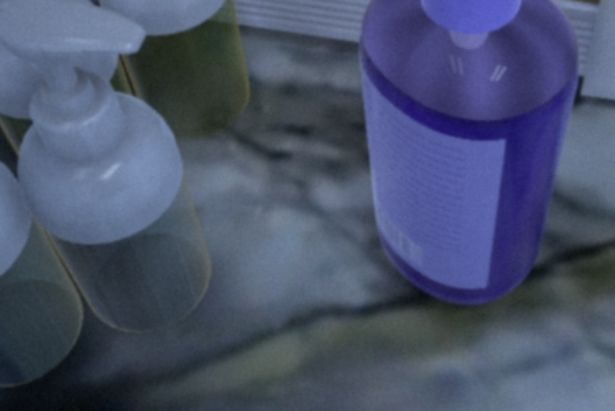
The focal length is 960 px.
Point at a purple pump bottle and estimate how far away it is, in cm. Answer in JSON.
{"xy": [432, 107], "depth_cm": 29.1}
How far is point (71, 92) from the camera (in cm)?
29.9
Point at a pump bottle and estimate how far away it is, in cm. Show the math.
Pixel: (141, 194)
Edge pixels: (51, 243), (189, 190)
Size in the image = √((189 − 51)² + (243 − 190)²) = 148 px
Physical size ≈ 5.1 cm
Depth = focal length × physical size ÷ size in the image = 960 × 5.1 ÷ 148 = 33.1 cm
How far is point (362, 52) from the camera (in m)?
0.312
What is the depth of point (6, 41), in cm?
27.4
